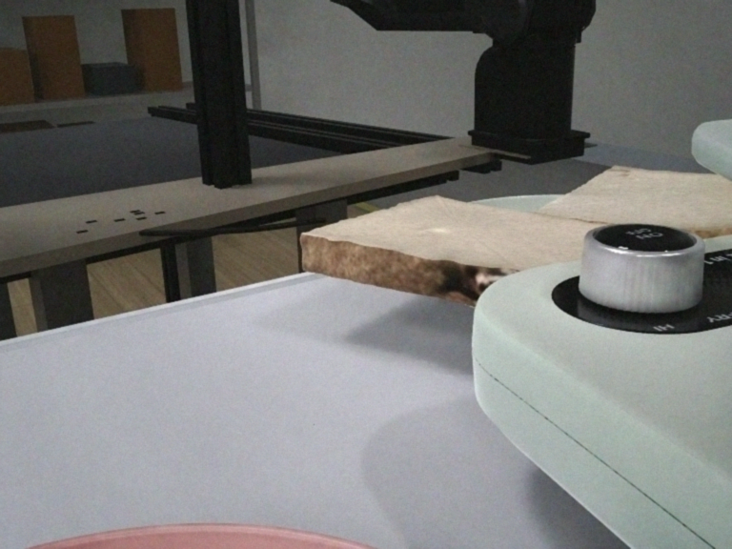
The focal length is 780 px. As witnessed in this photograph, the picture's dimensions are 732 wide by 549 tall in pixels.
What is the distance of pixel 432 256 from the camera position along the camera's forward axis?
31.4 centimetres

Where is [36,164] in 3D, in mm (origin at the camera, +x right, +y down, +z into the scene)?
(-387, -129, 921)

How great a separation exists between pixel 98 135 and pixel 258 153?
306mm

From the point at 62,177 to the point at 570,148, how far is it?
0.53 m

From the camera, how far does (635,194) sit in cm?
42.2

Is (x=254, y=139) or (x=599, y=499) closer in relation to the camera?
(x=599, y=499)

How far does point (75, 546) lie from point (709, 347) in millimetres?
149

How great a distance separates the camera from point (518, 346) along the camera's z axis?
0.660ft

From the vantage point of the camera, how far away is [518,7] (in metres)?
0.69

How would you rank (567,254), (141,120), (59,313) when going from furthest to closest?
1. (141,120)
2. (59,313)
3. (567,254)

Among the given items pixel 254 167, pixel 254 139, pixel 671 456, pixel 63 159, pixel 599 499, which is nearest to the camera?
pixel 671 456

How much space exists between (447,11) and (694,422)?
0.71 m

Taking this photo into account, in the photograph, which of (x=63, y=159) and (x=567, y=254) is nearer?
(x=567, y=254)

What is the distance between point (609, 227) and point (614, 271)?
22 mm

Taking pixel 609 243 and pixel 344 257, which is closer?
pixel 609 243

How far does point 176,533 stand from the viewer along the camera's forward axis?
0.426 feet

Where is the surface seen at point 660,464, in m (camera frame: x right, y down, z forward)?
(0.058, 0.037, 0.155)

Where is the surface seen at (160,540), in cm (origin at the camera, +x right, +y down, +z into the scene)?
(-3.4, 4.4, 13.0)

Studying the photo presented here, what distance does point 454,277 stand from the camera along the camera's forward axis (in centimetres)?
30.8

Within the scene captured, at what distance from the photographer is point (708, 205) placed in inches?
15.47

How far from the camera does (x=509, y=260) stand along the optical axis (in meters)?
0.31

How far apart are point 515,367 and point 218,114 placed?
47.5 centimetres

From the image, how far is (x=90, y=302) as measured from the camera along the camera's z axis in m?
0.69
